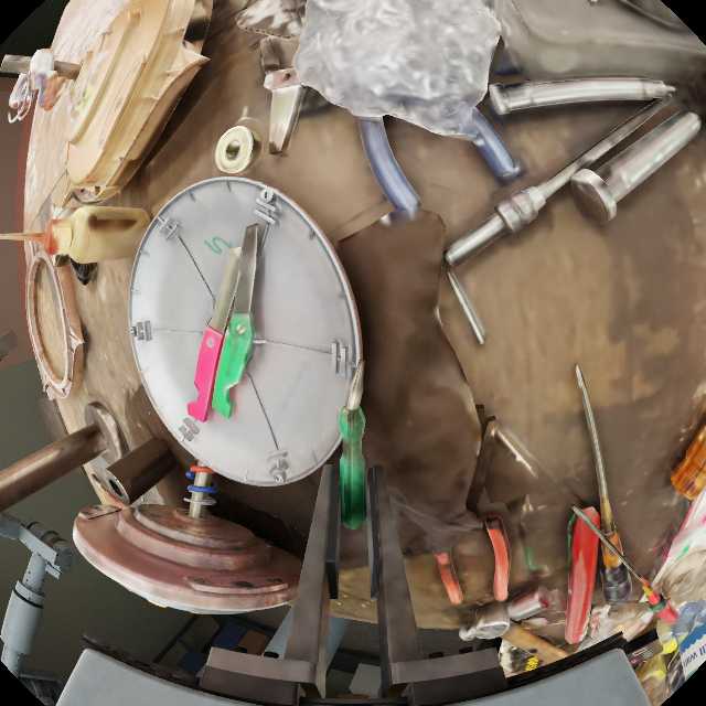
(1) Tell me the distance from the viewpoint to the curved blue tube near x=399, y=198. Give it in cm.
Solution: 14.1
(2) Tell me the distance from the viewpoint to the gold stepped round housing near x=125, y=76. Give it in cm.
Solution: 12.7
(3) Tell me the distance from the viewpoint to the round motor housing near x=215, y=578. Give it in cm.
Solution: 15.3
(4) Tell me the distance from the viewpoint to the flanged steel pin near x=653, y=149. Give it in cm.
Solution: 8.7
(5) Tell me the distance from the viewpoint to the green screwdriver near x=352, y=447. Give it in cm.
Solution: 12.5
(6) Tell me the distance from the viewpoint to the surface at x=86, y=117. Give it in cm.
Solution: 13.9
